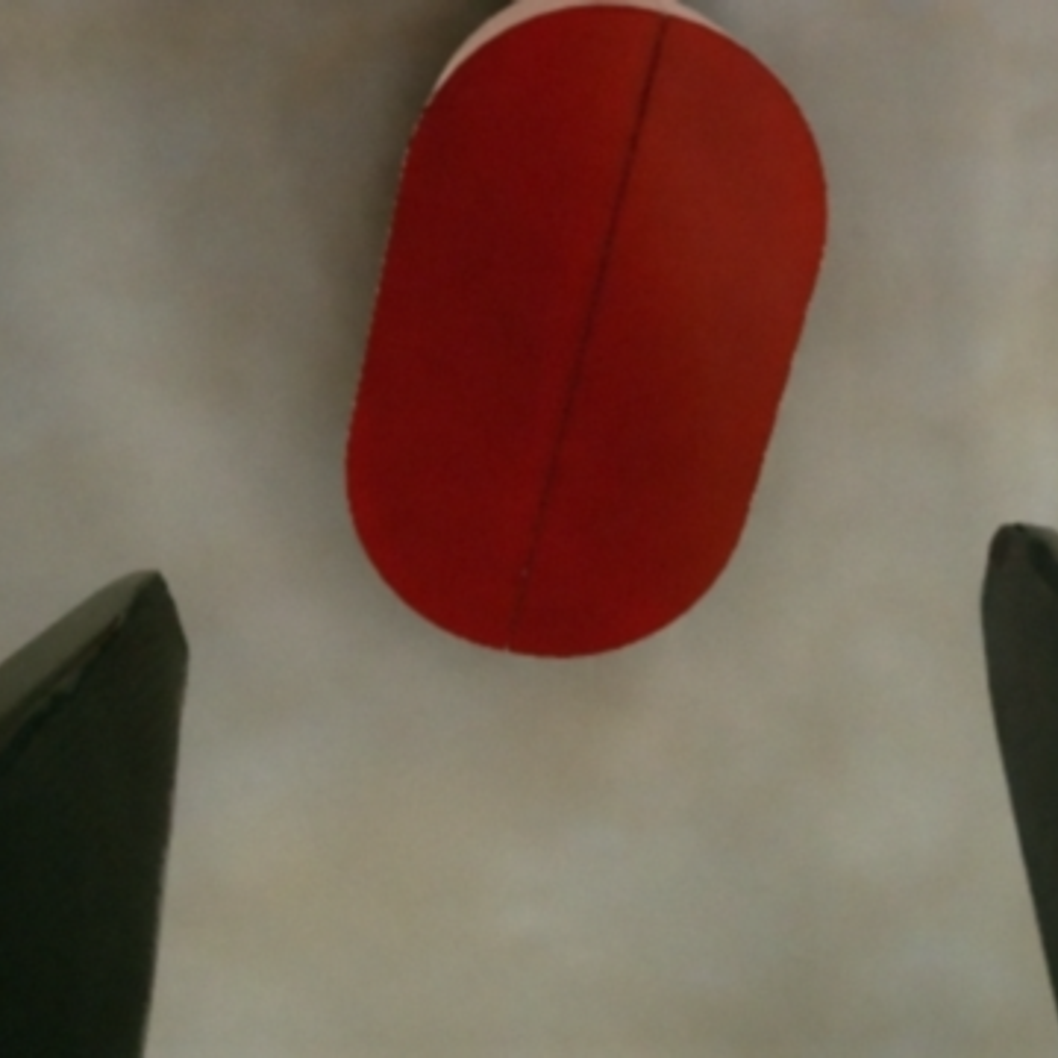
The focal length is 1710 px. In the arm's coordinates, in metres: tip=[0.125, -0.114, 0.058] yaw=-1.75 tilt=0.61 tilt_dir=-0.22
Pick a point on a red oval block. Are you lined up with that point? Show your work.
Red oval block: pixel (586, 489)
Going straight down, the gripper lands at: (576, 460)
Gap right in the picture ≈ 0.001 m
Gap up in the picture ≈ -0.003 m
Picture right, in the arm's axes = (cos(yaw), sin(yaw)) = (cos(-1.75), sin(-1.75)) = (-0.178, -0.984)
Picture up, in the arm's axes = (-sin(yaw), cos(yaw)) = (0.984, -0.178)
Move = gap right × picture right + gap up × picture up = 0.001 × (-0.178, -0.984) + (-0.003) × (0.984, -0.178) = (-0.003, 0.000) m
New position = tip + move = (0.125, -0.114) + (-0.003, 0.000) = (0.122, -0.114) m
Distance to move = √((-0.003)² + 0.000²) = 0.003 m
Lined up (within 0.02 m)? 0.003 < 0.02, so yes
